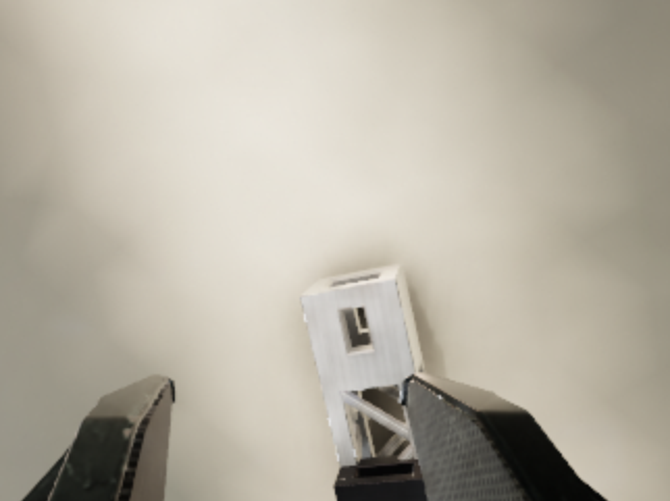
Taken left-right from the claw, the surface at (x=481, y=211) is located 50 mm to the right.
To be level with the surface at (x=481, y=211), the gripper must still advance 46 mm.
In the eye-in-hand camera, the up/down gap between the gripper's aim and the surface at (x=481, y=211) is 19 mm up.
